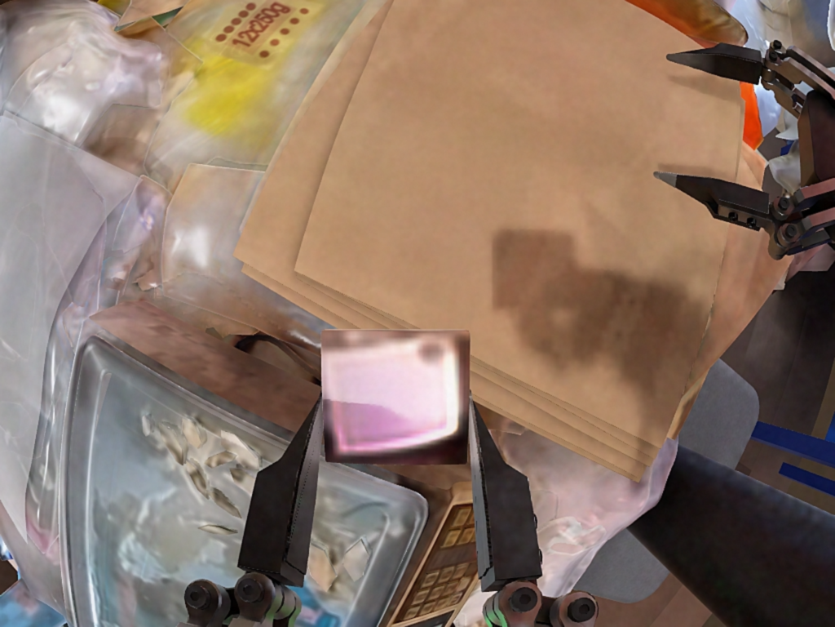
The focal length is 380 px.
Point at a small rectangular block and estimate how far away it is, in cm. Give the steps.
Pixel: (373, 379)
Edges: (322, 397), (469, 397)
Apparent size = 469 - 322 = 147 px
Physical size ~ 4.5 cm
Distance = focal length * physical size / apparent size = 380 * 4.5 / 147 = 11.6 cm
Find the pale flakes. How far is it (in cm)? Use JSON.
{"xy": [233, 453], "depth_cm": 18.0}
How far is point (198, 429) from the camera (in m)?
0.184
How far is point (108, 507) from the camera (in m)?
0.180
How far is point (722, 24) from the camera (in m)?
0.211
